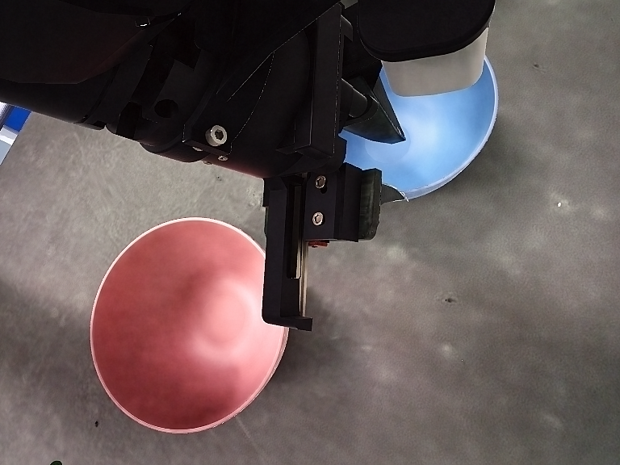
Q: The red bowl located at <176, 371> and the surface at <219, 85>: which of them is farther from the lens?
A. the surface at <219, 85>
B. the red bowl located at <176, 371>
A: B.
Q: Estimate the true distance between the red bowl located at <176, 371> and the surface at <337, 67>.
A. 14 cm
B. 27 cm
A: B.
Q: Depth reading at the surface at <513, 215>?
A. 20 cm
B. 30 cm
A: B.
Q: What's the range from the camera to the surface at <291, 96>?
A. 20 cm
B. 11 cm
C. 6 cm
D. 4 cm
A: B.
